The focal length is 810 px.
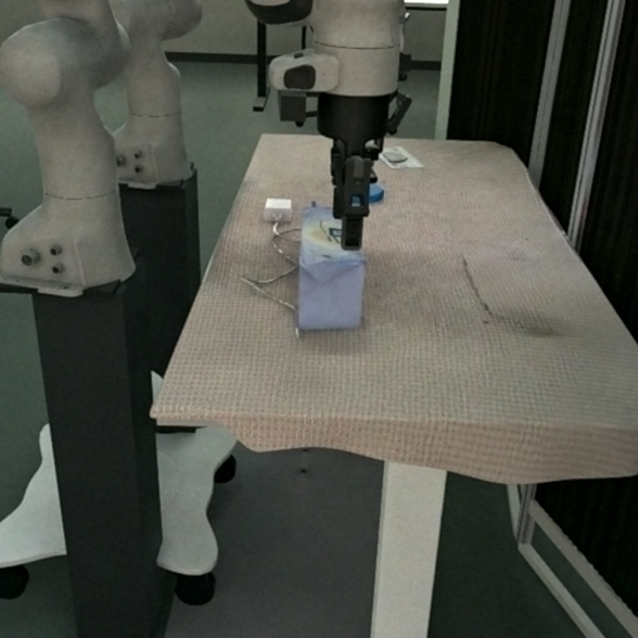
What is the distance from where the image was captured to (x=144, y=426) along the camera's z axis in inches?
56.53

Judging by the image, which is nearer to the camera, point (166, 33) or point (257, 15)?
point (257, 15)

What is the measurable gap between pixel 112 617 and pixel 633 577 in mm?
963

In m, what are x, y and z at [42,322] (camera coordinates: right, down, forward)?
(-0.430, 0.005, 1.265)

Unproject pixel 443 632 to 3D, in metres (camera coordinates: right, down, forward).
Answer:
(0.245, 0.617, 1.630)

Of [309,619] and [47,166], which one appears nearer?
[47,166]

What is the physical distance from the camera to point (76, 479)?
4.611 feet

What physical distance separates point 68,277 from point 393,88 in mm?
642

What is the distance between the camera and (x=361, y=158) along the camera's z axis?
31.51 inches

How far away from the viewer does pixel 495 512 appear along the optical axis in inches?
76.46

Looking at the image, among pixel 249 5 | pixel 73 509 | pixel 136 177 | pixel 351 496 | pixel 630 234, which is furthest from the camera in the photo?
pixel 351 496

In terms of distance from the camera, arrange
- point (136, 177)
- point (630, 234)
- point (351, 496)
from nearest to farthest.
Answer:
1. point (630, 234)
2. point (136, 177)
3. point (351, 496)

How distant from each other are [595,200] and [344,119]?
0.772 meters

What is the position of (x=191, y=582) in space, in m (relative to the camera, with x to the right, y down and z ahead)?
(-0.252, 0.519, 1.627)

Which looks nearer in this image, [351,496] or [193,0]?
[193,0]

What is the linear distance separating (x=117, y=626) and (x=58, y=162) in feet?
2.974

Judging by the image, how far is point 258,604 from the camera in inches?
65.85

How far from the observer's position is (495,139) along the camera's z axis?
6.757 feet

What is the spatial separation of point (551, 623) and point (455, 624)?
7.72 inches

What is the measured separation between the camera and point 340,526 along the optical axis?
6.168 feet

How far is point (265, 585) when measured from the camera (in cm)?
171.9

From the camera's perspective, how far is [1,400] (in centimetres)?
229.1

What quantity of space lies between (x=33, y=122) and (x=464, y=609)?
1246mm
